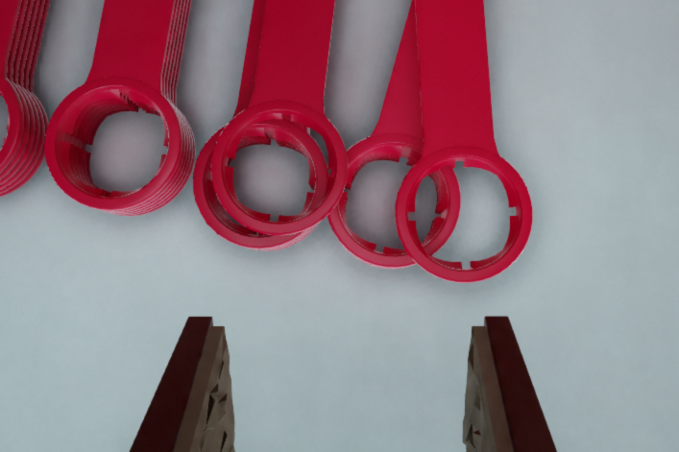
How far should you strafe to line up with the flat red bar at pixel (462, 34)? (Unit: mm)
right by 31 millimetres

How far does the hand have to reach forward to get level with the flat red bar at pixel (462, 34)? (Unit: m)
0.133 metres

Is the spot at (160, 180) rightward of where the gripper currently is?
no

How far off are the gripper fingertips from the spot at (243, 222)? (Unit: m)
0.110 metres

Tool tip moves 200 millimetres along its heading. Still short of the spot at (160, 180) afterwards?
no

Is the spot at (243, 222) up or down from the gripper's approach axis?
down

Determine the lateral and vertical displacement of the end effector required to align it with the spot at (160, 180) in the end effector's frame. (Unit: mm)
left by 57 millimetres, down by 20 millimetres

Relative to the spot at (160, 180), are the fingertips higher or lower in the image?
lower

